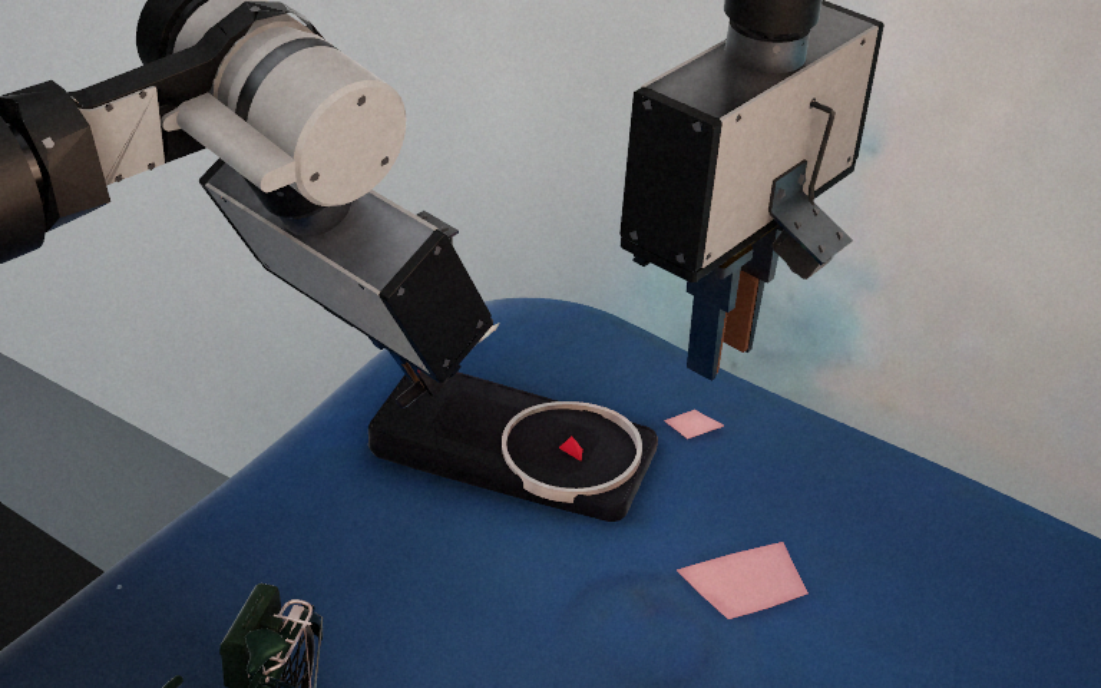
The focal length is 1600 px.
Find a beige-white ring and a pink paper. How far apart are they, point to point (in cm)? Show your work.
Beige-white ring: at (612, 416), depth: about 98.0 cm
Pink paper: at (771, 584), depth: about 89.3 cm
Gap in the image plane: about 12.4 cm
Depth gap = 98.0 - 89.3 = 8.7 cm
Distance = sqrt(gap in the image plane^2 + depth gap^2) = sqrt(12.4^2 + 8.7^2) = 15.1 cm
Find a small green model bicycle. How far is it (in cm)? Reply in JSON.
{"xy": [275, 645], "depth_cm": 71.9}
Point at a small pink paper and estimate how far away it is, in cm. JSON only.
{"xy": [688, 420], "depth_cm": 99.6}
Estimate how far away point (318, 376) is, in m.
1.849
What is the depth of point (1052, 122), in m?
1.186
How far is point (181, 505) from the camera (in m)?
2.018
